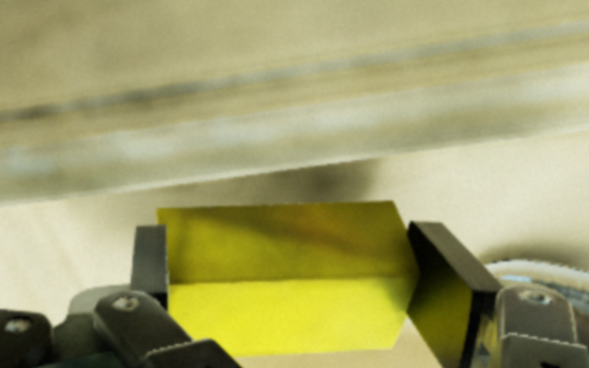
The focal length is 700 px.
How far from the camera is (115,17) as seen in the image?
0.416 ft

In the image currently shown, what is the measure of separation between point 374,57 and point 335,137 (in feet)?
0.051

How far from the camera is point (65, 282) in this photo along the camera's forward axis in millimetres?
211

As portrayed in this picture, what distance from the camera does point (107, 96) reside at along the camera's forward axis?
4.87 inches

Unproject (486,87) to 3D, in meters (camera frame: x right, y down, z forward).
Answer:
(0.031, -0.015, 0.127)

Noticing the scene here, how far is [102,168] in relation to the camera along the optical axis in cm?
13.2

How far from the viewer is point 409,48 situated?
0.406 feet

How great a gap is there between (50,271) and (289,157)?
10.8 centimetres

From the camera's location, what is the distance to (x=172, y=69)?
0.406 feet

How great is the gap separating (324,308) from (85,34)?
0.081 metres

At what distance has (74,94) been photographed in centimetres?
12.3

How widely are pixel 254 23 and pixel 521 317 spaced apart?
6.7 centimetres

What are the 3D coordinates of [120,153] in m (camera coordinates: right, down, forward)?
(-0.033, -0.006, 0.130)

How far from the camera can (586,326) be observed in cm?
13.4

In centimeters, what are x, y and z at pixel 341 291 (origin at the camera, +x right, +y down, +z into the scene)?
(1.0, 2.5, 16.1)

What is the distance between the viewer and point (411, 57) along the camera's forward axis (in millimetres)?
126
